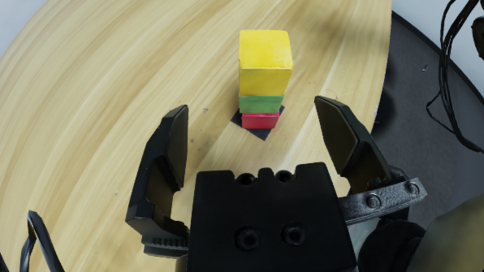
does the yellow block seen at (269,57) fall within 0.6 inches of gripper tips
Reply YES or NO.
NO
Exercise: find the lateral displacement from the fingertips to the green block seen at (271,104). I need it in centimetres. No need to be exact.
Right 2 centimetres
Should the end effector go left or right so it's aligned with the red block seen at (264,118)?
Right
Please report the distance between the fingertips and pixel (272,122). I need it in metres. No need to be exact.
About 0.10 metres
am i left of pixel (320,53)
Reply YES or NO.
YES
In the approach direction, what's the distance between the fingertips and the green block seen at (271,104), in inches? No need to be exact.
About 2 inches
